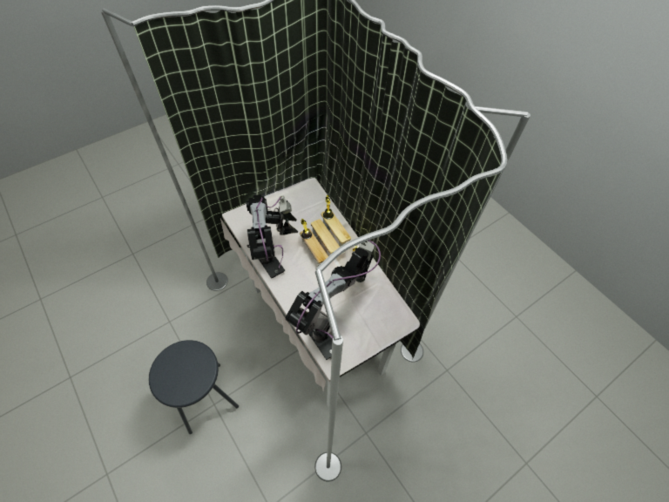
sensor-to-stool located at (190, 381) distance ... 2.01 m
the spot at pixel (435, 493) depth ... 2.19 m
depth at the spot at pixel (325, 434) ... 2.33 m
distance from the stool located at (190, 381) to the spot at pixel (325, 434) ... 0.79 m
